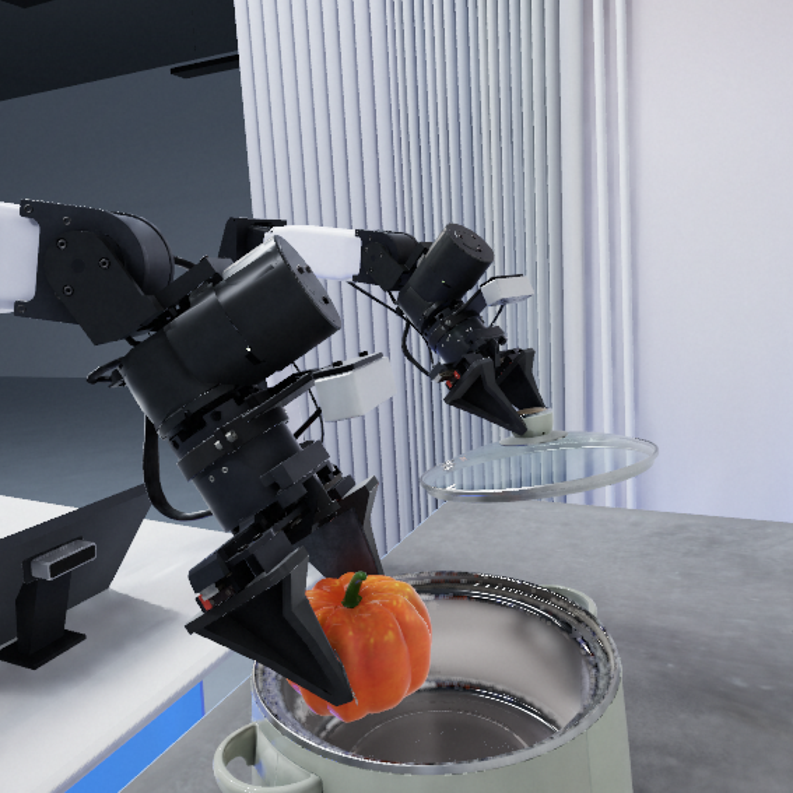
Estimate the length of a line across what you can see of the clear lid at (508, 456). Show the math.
Real size ≈ 21.3 cm
Endpoints: (429, 468), (638, 438)
Apparent size = √((638 - 429)² + (468 - 438)²) = 211 px
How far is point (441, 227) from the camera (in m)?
1.88
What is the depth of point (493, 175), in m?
1.80
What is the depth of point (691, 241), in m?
1.66
